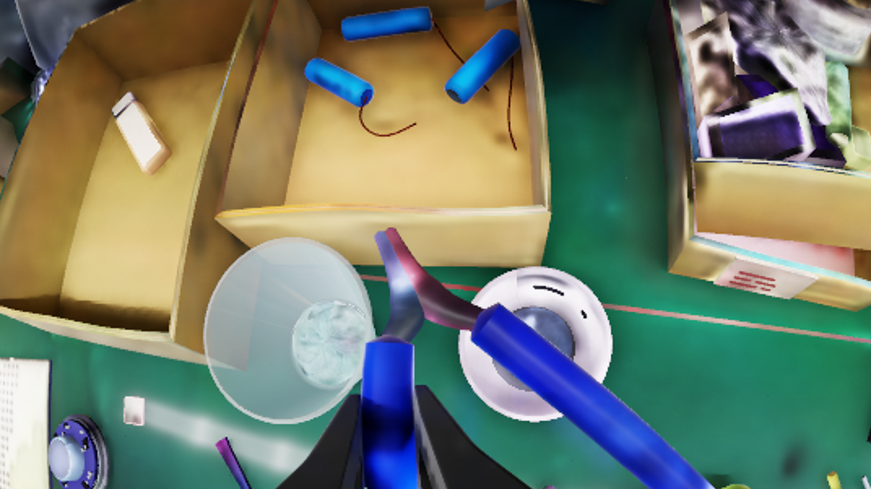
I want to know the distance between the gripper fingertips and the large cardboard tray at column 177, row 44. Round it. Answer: 32 centimeters.
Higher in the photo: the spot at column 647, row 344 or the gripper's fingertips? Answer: The spot at column 647, row 344.
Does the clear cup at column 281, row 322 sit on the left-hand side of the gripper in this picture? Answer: Yes.
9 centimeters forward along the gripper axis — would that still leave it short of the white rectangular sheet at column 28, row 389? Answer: Yes.
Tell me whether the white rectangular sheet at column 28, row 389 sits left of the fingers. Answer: Yes.
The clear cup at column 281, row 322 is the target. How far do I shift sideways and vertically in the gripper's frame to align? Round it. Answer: Left: 5 centimeters / down: 5 centimeters.
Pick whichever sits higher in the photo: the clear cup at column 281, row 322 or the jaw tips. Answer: The clear cup at column 281, row 322.
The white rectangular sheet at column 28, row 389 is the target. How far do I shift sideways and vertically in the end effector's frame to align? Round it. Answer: Left: 28 centimeters / down: 13 centimeters.
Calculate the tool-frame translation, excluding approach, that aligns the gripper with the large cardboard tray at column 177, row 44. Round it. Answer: Left: 15 centimeters / up: 10 centimeters.
